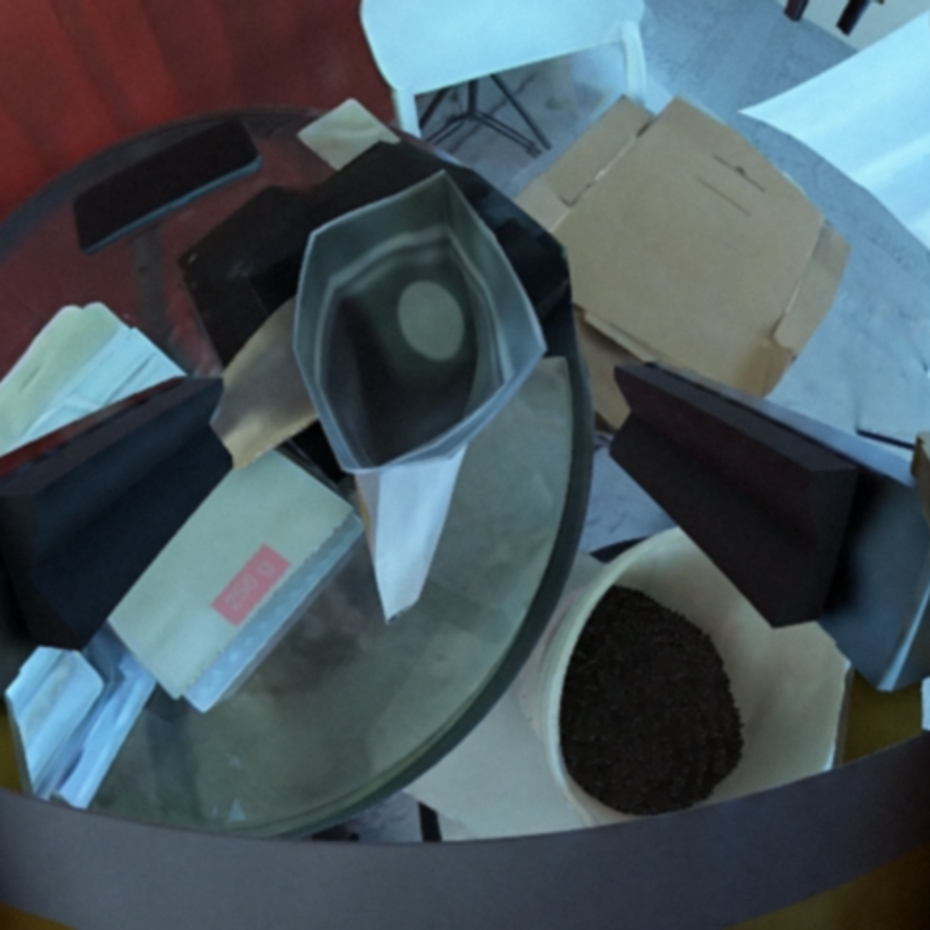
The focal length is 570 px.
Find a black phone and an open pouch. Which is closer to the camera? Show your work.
Black phone: at (171, 173), depth ≈ 39.6 cm
Open pouch: at (396, 407), depth ≈ 21.9 cm
Compare the depths: 21.9 < 39.6
Closer to the camera: open pouch
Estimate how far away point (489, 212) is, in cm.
35.4
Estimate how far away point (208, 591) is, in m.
0.26
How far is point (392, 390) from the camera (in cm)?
20.5
